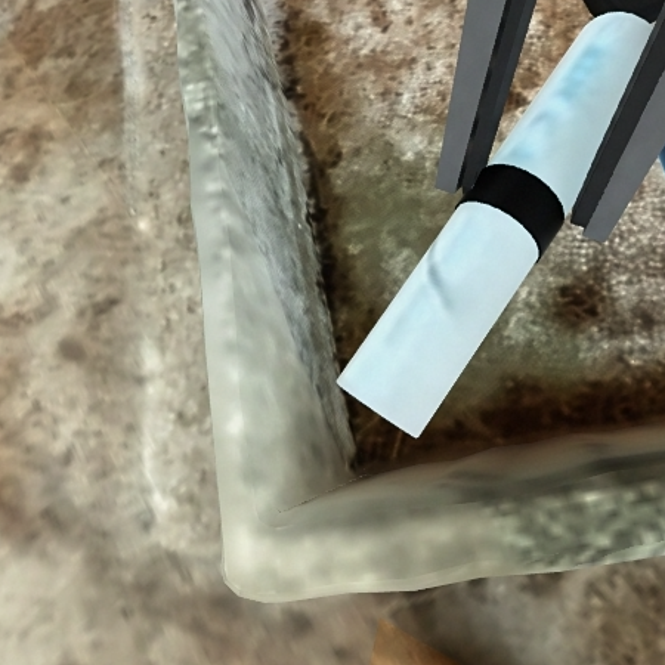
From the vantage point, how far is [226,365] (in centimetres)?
10.1

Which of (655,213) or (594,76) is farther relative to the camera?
(655,213)

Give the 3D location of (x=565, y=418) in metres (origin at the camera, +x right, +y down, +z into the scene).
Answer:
(0.071, 0.026, 0.119)

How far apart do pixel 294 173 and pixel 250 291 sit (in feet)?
0.245

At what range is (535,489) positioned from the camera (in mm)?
73

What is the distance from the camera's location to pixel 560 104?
76mm

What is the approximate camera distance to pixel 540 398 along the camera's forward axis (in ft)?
0.404

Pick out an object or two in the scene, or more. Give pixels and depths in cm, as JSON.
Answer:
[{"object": "white cylinder", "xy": [512, 198], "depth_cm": 7.3}]

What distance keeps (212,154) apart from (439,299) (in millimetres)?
80

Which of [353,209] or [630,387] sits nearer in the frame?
[630,387]

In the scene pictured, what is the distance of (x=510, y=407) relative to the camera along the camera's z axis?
4.93 inches

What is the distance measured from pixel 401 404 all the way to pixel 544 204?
44 millimetres

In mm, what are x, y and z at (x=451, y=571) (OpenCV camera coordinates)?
(22, 44, 74)

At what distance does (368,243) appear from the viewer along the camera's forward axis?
15.7 cm

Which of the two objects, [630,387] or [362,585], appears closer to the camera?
[362,585]

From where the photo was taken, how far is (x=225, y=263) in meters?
0.109

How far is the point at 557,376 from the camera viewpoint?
123mm

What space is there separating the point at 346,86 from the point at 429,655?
21.2 cm
